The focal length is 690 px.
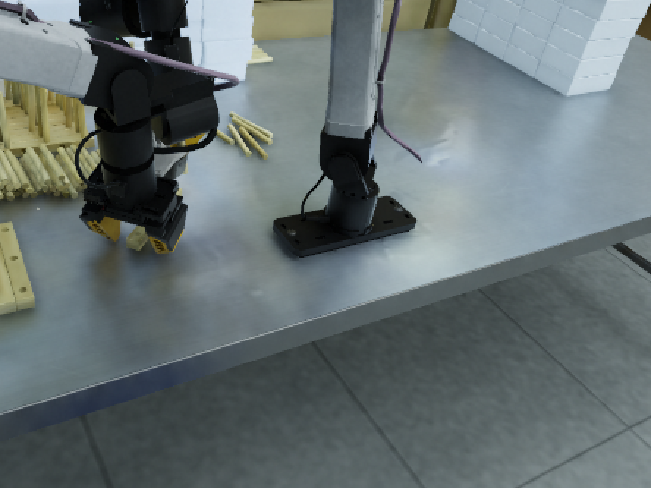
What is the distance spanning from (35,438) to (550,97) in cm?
129.8

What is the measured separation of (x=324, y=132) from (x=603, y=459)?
1.255m

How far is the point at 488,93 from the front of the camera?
1425 millimetres

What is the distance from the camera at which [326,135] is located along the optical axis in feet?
2.716

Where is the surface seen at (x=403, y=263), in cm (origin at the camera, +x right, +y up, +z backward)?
(10.2, -2.4, -90.7)

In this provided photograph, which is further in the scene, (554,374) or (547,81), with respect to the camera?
(554,374)

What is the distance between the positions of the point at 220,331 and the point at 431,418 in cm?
105.7

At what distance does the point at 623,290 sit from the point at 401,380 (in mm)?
924

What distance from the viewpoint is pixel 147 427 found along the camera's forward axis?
1505 mm

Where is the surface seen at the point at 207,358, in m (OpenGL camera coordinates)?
(-0.125, -0.121, -0.727)

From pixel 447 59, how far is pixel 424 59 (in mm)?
61

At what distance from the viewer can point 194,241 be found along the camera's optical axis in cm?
86.2

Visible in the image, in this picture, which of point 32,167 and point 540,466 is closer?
point 32,167

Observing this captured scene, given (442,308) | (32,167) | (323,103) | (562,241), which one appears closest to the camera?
(32,167)

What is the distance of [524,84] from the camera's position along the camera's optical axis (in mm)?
1500

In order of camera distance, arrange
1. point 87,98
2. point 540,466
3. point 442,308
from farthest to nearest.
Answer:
point 442,308 > point 540,466 > point 87,98

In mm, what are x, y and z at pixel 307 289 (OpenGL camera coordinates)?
(-23, -54, -829)

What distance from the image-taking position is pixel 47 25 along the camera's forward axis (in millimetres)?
580

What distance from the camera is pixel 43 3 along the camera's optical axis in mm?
985

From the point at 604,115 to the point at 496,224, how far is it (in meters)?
0.577

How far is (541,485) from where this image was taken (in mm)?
1593

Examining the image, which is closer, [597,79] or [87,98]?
[87,98]

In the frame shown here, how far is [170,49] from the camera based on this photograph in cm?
79.0
